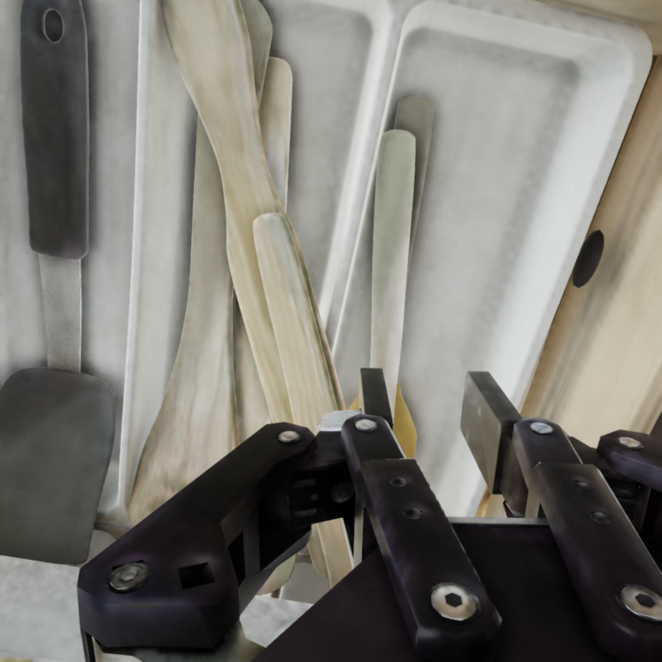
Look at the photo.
To center on the black turner seen at <40, 405>, the arm must translate left.
To center on the wooden spatula seen at <304, 402>, the arm must translate left.
To center on pixel <255, 325>, the arm must translate left.
To center on pixel <333, 563>, the arm must translate left.
Getting the TCP in line with pixel <425, 6> takes 0.007 m right and 0.130 m up.
The separation between the fingertips and the utensil seen at <396, 147> measures 0.128 m.
